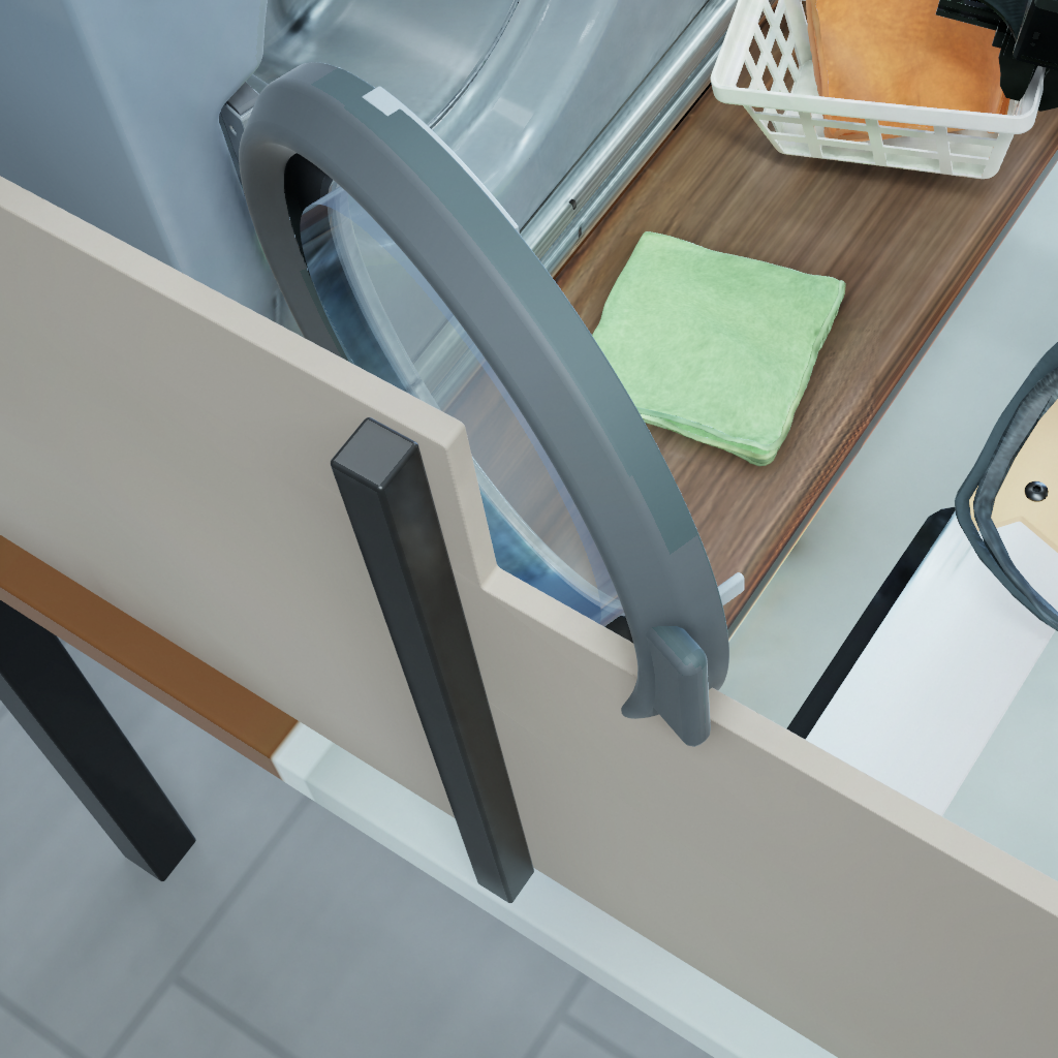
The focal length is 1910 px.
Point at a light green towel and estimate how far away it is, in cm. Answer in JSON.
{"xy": [683, 346], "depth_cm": 89.3}
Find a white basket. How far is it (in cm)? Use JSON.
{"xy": [933, 156], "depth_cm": 88.7}
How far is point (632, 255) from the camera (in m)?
0.925
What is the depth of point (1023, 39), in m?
0.783
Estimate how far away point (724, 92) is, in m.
0.872
